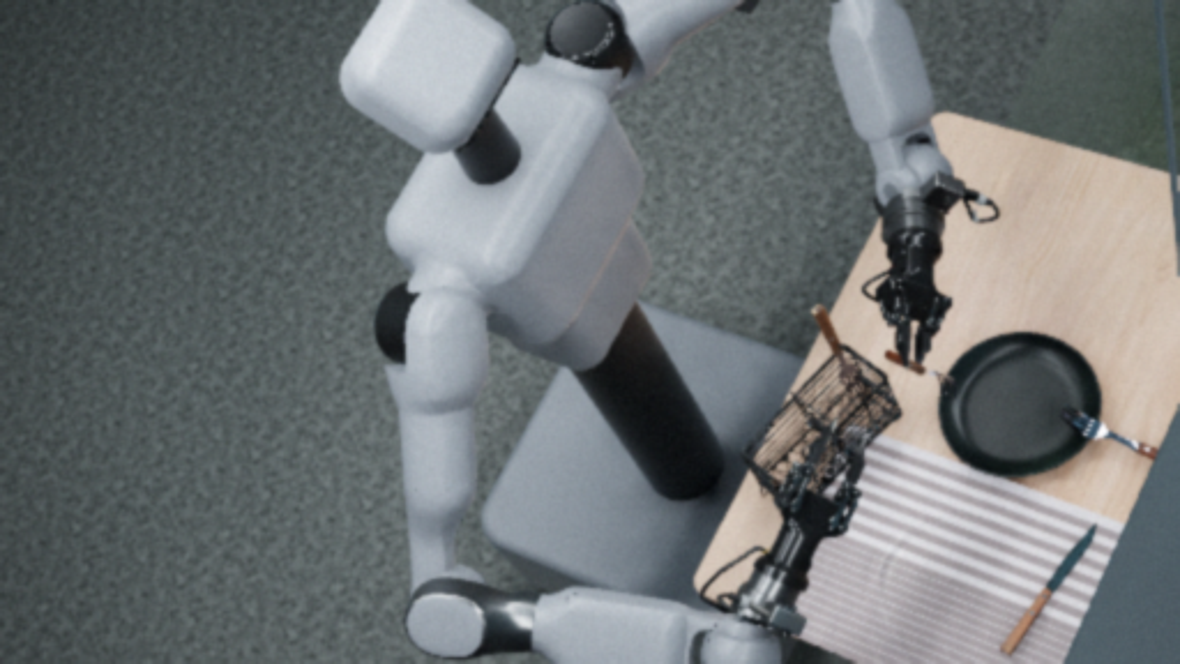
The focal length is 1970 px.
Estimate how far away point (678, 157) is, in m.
3.697
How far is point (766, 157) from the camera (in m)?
3.639
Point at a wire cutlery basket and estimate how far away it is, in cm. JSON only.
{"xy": [872, 388], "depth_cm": 265.6}
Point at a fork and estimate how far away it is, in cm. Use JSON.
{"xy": [1151, 453], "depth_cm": 250.3}
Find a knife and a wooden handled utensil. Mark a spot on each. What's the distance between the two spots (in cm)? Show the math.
Knife: pixel (1008, 646), depth ≈ 245.9 cm
Wooden handled utensil: pixel (833, 342), depth ≈ 256.3 cm
Offset in the image plane ≈ 43.2 cm
Depth offset = 256.3 − 245.9 = 10.4 cm
Straight-line distance = √(offset in the image plane² + depth offset²) = √(43.2² + 10.4²) = 44.4 cm
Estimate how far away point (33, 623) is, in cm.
364.9
